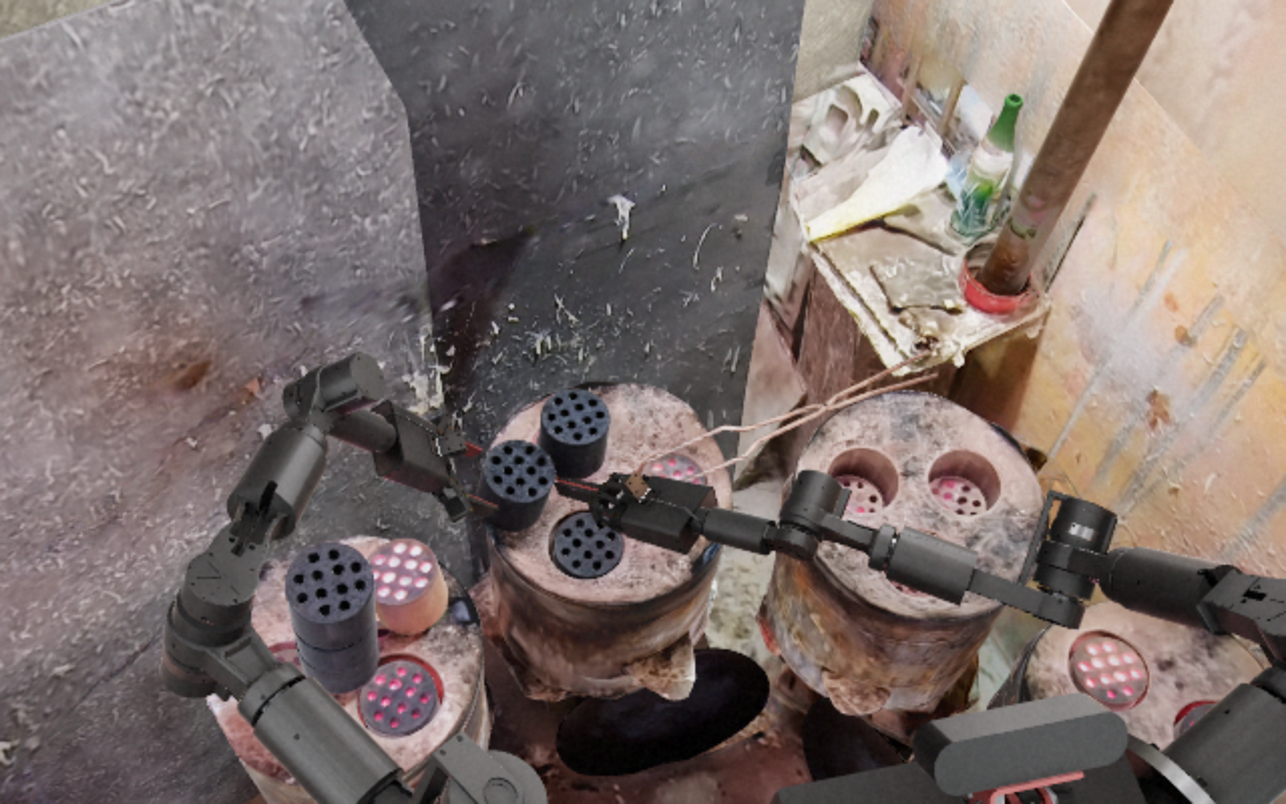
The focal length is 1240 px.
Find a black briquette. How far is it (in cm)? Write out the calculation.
Position in the image: (509, 471)
Edges: (502, 530), (527, 442)
Span in the image = sqrt((527 - 502)^2 + (530 - 442)^2) = 91 px
True span: about 13.0 cm
Distance = focal length * true span / span in the image = 1240 * 13.0 / 91 = 177.1 cm
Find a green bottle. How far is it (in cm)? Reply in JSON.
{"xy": [981, 193], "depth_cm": 203.2}
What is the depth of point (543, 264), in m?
1.804
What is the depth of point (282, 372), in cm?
164.1
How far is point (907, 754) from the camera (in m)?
2.289
